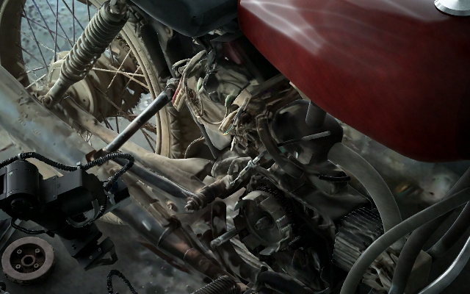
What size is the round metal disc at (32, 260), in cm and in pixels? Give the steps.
Real span: about 10.5 cm
Edges: (2, 264), (55, 258)
Span in pixels = sqrt((55 - 2)^2 + (264 - 258)^2) = 53 px
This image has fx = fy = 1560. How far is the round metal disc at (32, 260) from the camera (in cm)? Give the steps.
Depth = focal length * real span / span in pixels = 1560 * 10.5 / 53 = 309.1 cm
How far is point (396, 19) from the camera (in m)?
2.287
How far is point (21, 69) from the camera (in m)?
3.168
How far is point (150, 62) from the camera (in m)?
2.792
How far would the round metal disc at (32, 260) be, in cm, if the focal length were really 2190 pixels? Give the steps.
Depth = focal length * real span / span in pixels = 2190 * 10.5 / 53 = 433.9 cm
